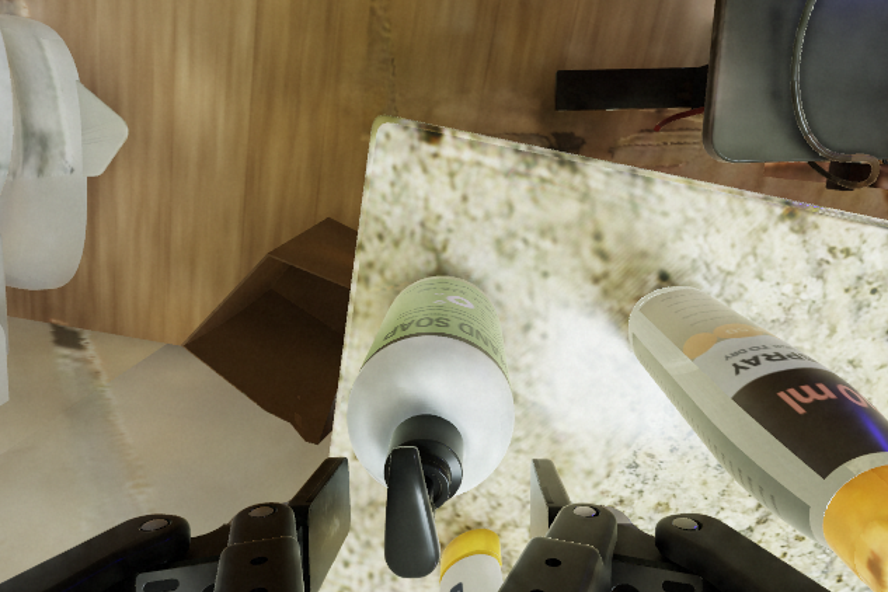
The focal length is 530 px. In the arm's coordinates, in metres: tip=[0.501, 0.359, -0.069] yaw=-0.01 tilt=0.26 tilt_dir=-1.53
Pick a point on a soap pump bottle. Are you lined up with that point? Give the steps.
Soap pump bottle: at (432, 316)
Going straight down, the gripper lands at: (442, 456)
Error right in the picture: about -0.007 m
Error up in the picture: about 0.026 m
Picture right, in the arm's axes = (cos(yaw), sin(yaw)) = (cos(-0.01), sin(-0.01)) = (1.000, -0.010)
Picture up, in the arm's axes = (-sin(yaw), cos(yaw)) = (0.010, 1.000)
Move = error right * picture right + error up * picture up = -0.007 * (1.000, -0.010) + 0.026 * (0.010, 1.000) = (-0.007, 0.026) m
Target = tip + move = (0.501, 0.359) + (-0.007, 0.026) = (0.494, 0.385) m
Length of the move = sqrt((-0.007)^2 + 0.026^2) = 0.027 m
Lined up (within 0.02 m)? 0.027 >= 0.02, so no
